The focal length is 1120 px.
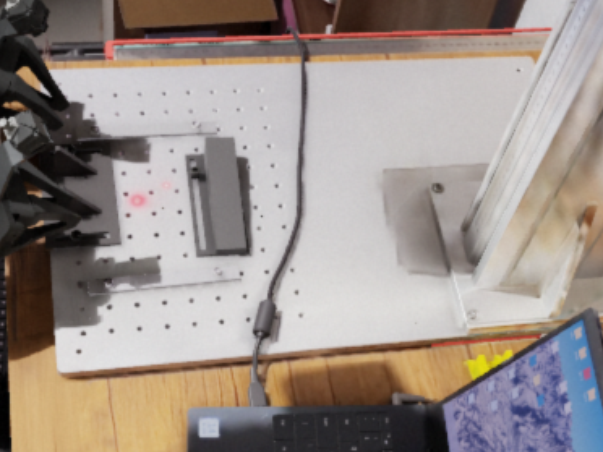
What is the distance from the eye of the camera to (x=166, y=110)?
3.853 feet

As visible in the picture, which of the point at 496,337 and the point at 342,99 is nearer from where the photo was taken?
the point at 496,337

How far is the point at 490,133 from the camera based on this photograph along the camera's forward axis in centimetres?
121.8

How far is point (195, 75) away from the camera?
3.955 feet

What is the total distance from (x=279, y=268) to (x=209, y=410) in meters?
0.161

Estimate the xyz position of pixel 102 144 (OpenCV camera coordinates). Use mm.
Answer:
(-199, -81, 1132)

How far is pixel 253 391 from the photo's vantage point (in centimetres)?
100.9

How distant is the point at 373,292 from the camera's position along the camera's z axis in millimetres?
1086

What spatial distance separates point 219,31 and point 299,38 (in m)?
0.869

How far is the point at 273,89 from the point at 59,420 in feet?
1.408

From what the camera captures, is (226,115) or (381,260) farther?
(226,115)

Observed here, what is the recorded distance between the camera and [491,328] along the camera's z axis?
1.070 m

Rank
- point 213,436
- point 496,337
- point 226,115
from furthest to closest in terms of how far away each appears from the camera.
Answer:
1. point 226,115
2. point 496,337
3. point 213,436

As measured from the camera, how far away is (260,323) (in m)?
1.029

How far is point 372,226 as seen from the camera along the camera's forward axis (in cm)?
112.9

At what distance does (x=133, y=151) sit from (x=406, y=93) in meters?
0.308

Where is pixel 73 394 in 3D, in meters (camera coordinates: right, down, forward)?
(-0.202, 0.150, 1.000)
